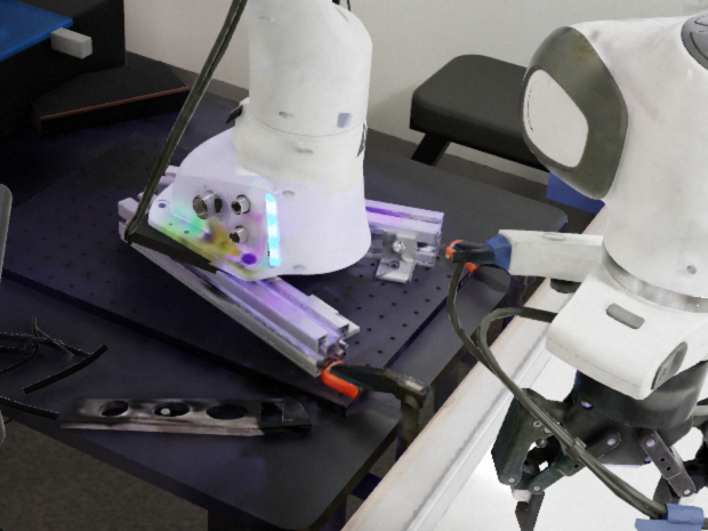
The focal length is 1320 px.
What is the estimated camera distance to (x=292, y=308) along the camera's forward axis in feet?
3.995

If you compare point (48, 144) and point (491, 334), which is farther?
point (491, 334)

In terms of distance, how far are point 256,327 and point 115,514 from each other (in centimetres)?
93.6

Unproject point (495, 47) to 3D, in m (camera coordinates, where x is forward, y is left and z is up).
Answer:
(2.727, -0.292, 0.452)

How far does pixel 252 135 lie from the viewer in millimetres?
1210

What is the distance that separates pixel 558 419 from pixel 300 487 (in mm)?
359

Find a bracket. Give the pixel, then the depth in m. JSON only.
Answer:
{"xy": [295, 415], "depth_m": 1.168}

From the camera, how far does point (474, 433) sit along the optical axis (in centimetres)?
113.8

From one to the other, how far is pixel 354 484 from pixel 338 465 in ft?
0.071

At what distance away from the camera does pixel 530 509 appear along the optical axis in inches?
32.89

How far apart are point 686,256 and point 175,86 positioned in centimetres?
104.9

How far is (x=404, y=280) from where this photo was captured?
1.336 m

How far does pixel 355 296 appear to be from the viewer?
1.319 meters

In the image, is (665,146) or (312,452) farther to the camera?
(312,452)

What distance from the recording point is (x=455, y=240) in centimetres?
144.3

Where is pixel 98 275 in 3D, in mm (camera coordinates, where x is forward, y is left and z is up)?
(1319, 255, -10)

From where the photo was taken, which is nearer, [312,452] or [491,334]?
[312,452]

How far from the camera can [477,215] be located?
1.490m
